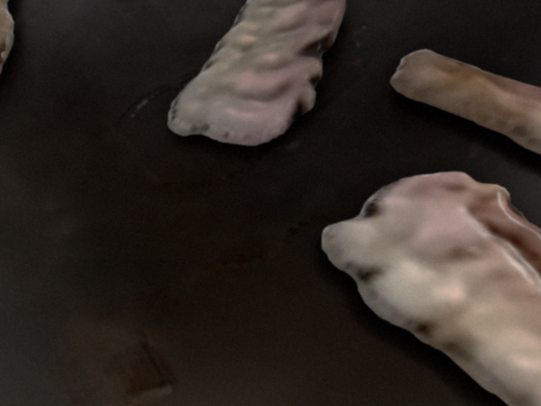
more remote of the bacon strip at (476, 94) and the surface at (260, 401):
The bacon strip at (476, 94).
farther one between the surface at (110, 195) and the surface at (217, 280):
The surface at (110, 195).
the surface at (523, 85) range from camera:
15.7 centimetres.
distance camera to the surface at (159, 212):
16.9 centimetres.
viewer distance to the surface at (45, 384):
14.2 centimetres.
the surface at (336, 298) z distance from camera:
14.0 centimetres.
